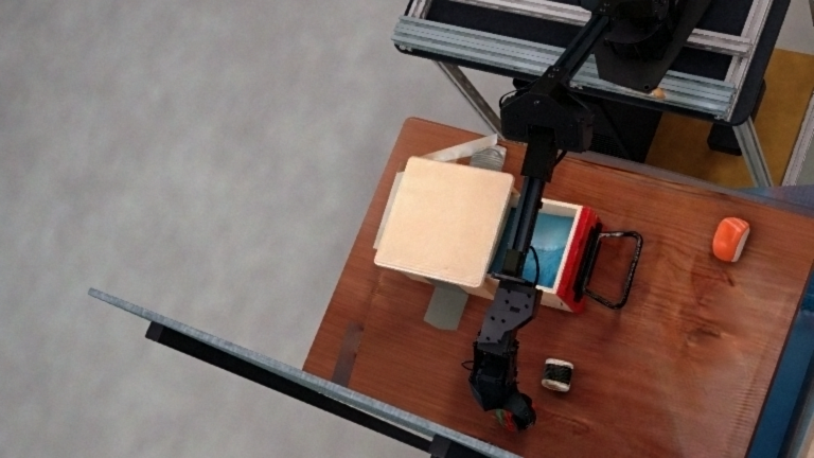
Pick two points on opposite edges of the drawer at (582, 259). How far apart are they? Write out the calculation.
True size ≈ 13.2 cm
Endpoints: (570, 311), (594, 213)
Apparent size = √((594 − 570)² + (311 − 213)²) = 101 px
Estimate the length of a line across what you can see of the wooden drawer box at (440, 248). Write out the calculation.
True size ≈ 22.5 cm
Endpoints: (424, 321), (461, 164)
Apparent size = √((461 − 424)² + (321 − 164)²) = 161 px
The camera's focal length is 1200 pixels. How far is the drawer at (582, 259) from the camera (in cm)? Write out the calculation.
Distance from the camera = focal length × true size ÷ apparent size = 1200 × 13.2 ÷ 101 = 156.8 cm
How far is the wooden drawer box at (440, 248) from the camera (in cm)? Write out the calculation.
Distance from the camera = focal length × true size ÷ apparent size = 1200 × 22.5 ÷ 161 = 167.7 cm
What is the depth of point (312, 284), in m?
2.52
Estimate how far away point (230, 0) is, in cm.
285.6
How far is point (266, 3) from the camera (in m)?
2.81
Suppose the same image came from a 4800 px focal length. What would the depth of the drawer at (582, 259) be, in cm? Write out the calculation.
Distance from the camera = focal length × true size ÷ apparent size = 4800 × 13.2 ÷ 101 = 627.3 cm
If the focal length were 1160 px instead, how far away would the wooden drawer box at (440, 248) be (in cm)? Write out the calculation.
Distance from the camera = focal length × true size ÷ apparent size = 1160 × 22.5 ÷ 161 = 162.1 cm
